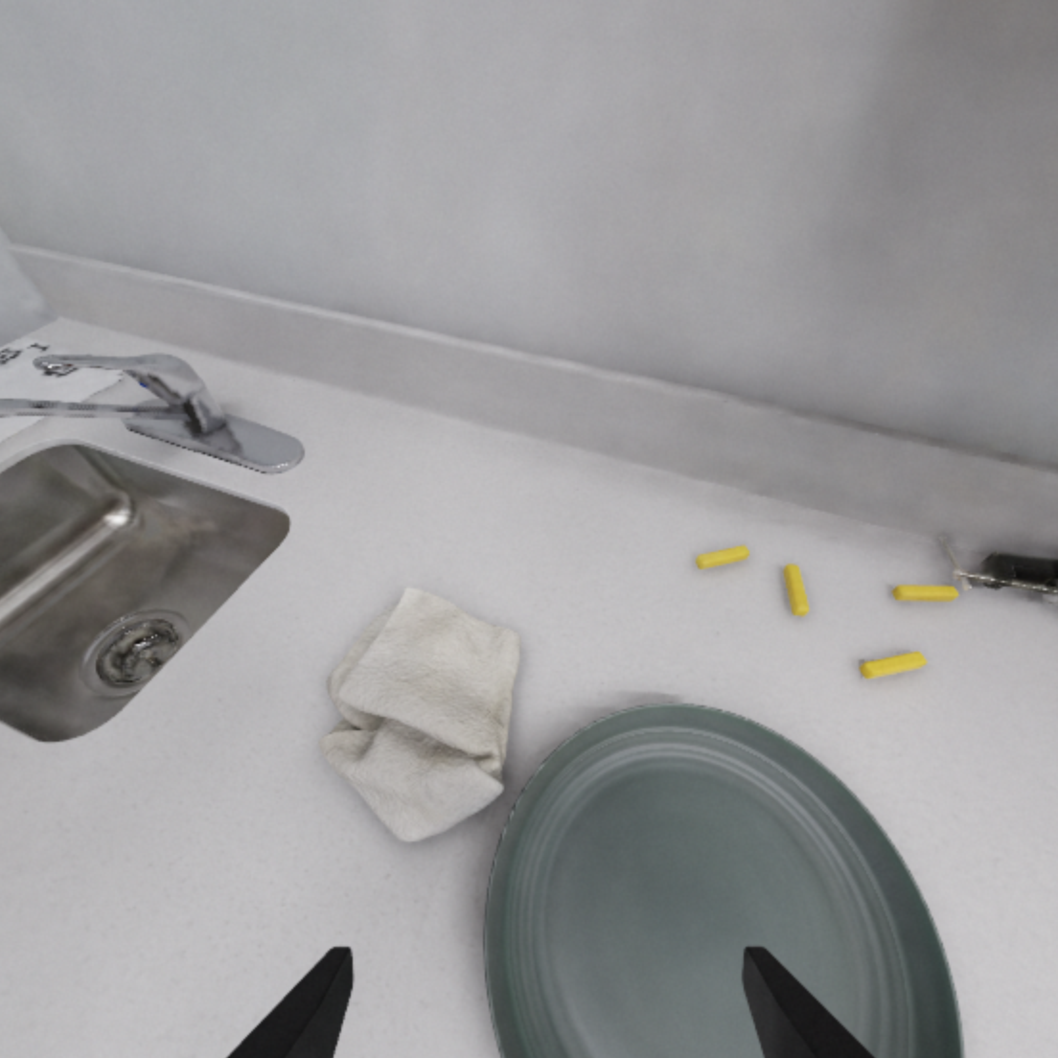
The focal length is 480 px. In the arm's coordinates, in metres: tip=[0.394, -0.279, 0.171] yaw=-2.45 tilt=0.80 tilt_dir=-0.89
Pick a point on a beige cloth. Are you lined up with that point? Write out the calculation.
Beige cloth: pixel (445, 687)
Spot straight below the gripper: (539, 946)
Offset right in the picture ≈ -0.069 m
Offset up in the picture ≈ 0.150 m
Picture right, in the arm's axes = (cos(yaw), sin(yaw)) = (cos(-2.45), sin(-2.45)) = (-0.770, -0.638)
Picture up, in the arm's axes = (-sin(yaw), cos(yaw)) = (0.638, -0.770)
Move = offset right × picture right + offset up × picture up = -0.069 × (-0.770, -0.638) + 0.150 × (0.638, -0.770) = (0.149, -0.071) m
Target = tip + move = (0.394, -0.279) + (0.149, -0.071) = (0.543, -0.350) m
Distance to move = √(0.149² + (-0.071)²) = 0.165 m
Lined up (within 0.02 m)? 0.165 ≥ 0.02, so no
